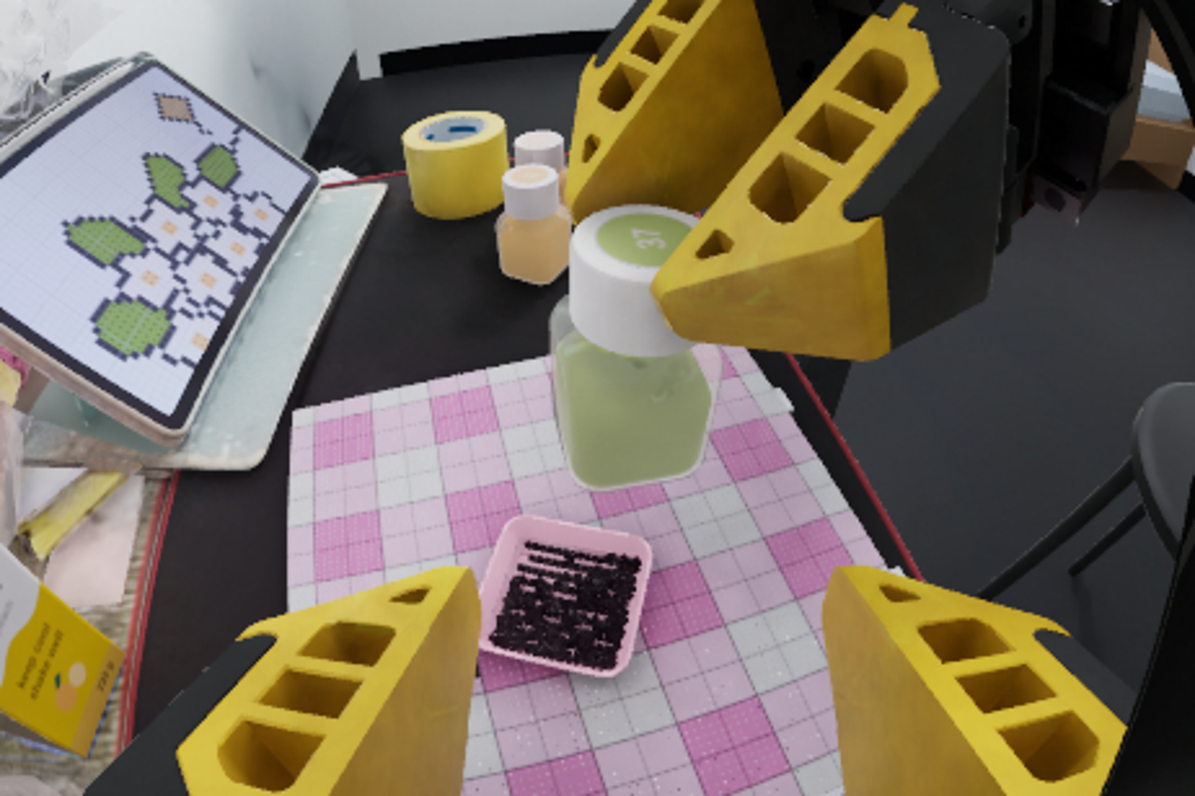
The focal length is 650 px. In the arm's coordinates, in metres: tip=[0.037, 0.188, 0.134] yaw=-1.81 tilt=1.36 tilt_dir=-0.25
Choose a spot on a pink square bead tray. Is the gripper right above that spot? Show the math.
Pink square bead tray: at (521, 536)
Where the gripper would land: (636, 740)
Error right in the image ≈ -0.040 m
Error up in the image ≈ 0.072 m
Image right, in the arm's axes = (cos(yaw), sin(yaw)) = (cos(-1.81), sin(-1.81)) = (-0.237, -0.972)
Image up, in the arm's axes = (-sin(yaw), cos(yaw)) = (0.972, -0.237)
Move = error right * image right + error up * image up = -0.040 * (-0.237, -0.972) + 0.072 * (0.972, -0.237) = (0.079, 0.022) m
Goal = tip + move = (0.037, 0.188) + (0.079, 0.022) = (0.116, 0.210) m
Length of the move = sqrt(0.079^2 + 0.022^2) = 0.082 m
Lined up (within 0.02 m)? 0.082 >= 0.02, so no
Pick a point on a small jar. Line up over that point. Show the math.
Small jar: at (598, 394)
Where the gripper would land: (636, 740)
Error right in the image ≈ -0.009 m
Error up in the image ≈ 0.036 m
Image right, in the arm's axes = (cos(yaw), sin(yaw)) = (cos(-1.81), sin(-1.81)) = (-0.237, -0.972)
Image up, in the arm's axes = (-sin(yaw), cos(yaw)) = (0.972, -0.237)
Move = error right * image right + error up * image up = -0.009 * (-0.237, -0.972) + 0.036 * (0.972, -0.237) = (0.037, 0.000) m
Goal = tip + move = (0.037, 0.188) + (0.037, 0.000) = (0.074, 0.188) m
Length of the move = sqrt(0.037^2 + 0.000^2) = 0.037 m
Lined up to begin with (within 0.02 m)? 0.037 >= 0.02, so no
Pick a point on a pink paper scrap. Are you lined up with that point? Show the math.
Pink paper scrap: at (96, 556)
Where the gripper would land: (636, 740)
Error right in the image ≈ -0.234 m
Error up in the image ≈ 0.047 m
Image right, in the arm's axes = (cos(yaw), sin(yaw)) = (cos(-1.81), sin(-1.81)) = (-0.237, -0.972)
Image up, in the arm's axes = (-sin(yaw), cos(yaw)) = (0.972, -0.237)
Move = error right * image right + error up * image up = -0.234 * (-0.237, -0.972) + 0.047 * (0.972, -0.237) = (0.101, 0.216) m
Goal = tip + move = (0.037, 0.188) + (0.101, 0.216) = (0.138, 0.404) m
Length of the move = sqrt(0.101^2 + 0.216^2) = 0.238 m
Lined up (within 0.02 m)? 0.238 >= 0.02, so no
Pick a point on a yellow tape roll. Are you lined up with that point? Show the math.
Yellow tape roll: at (474, 166)
Where the gripper would land: (636, 740)
Error right in the image ≈ -0.096 m
Error up in the image ≈ 0.308 m
Image right, in the arm's axes = (cos(yaw), sin(yaw)) = (cos(-1.81), sin(-1.81)) = (-0.237, -0.972)
Image up, in the arm's axes = (-sin(yaw), cos(yaw)) = (0.972, -0.237)
Move = error right * image right + error up * image up = -0.096 * (-0.237, -0.972) + 0.308 * (0.972, -0.237) = (0.322, 0.020) m
Goal = tip + move = (0.037, 0.188) + (0.322, 0.020) = (0.359, 0.208) m
Length of the move = sqrt(0.322^2 + 0.020^2) = 0.323 m
Lined up (within 0.02 m)? 0.323 >= 0.02, so no
